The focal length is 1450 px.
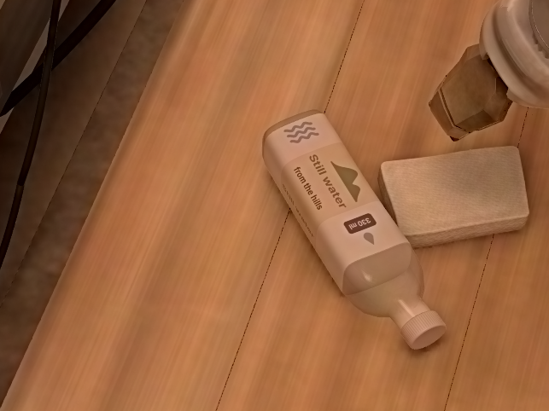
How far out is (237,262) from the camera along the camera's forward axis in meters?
1.121

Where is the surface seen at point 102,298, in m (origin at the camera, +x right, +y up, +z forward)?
(-0.130, -0.070, 1.096)

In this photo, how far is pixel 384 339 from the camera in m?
1.090

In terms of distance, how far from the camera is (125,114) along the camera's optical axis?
176.3 centimetres

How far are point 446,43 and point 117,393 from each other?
17.15 inches

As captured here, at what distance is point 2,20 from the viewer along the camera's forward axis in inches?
51.57

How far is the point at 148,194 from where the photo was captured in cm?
115.2

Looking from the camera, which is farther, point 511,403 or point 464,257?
point 464,257

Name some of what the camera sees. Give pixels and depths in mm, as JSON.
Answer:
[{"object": "white bottle", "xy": [361, 259], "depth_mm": 1067}, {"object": "white sponge", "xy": [414, 198], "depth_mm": 1139}]

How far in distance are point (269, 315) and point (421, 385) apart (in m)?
0.126

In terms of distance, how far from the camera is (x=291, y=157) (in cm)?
111.6

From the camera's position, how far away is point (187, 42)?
1.243 metres

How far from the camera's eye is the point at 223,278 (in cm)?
111.2

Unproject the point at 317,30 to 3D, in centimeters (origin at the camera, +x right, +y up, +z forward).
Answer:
(3.7, 15.3, 125.9)

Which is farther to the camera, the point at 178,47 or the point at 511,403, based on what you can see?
the point at 178,47

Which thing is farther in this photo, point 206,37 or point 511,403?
point 206,37

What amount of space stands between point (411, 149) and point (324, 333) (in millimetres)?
191

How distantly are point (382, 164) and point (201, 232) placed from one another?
0.154m
